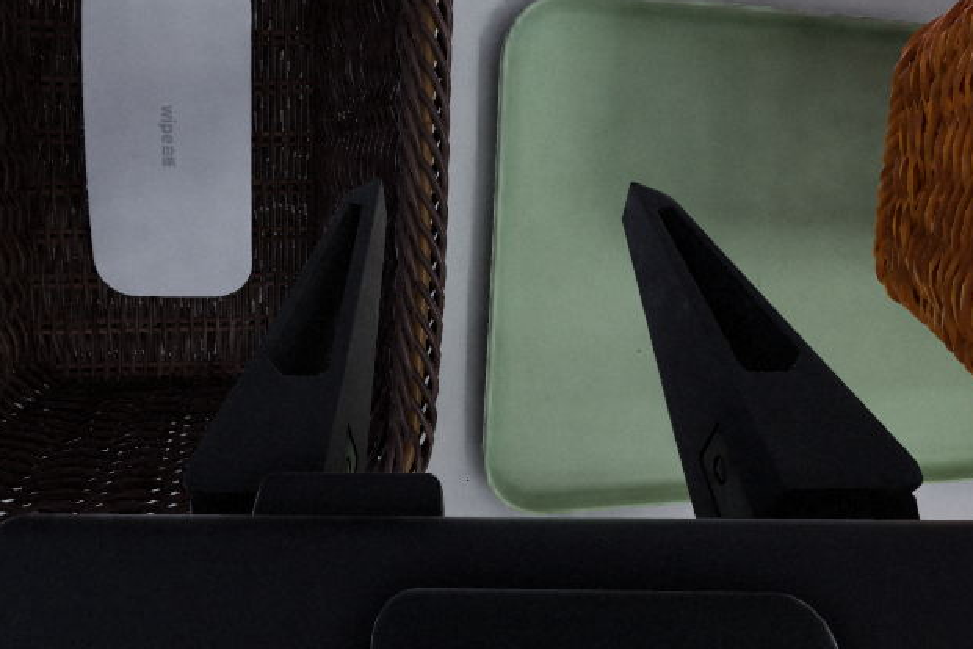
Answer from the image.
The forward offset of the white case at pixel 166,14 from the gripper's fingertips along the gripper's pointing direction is 4.9 inches.
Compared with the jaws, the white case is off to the left.
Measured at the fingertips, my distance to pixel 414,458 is 5.0 inches.
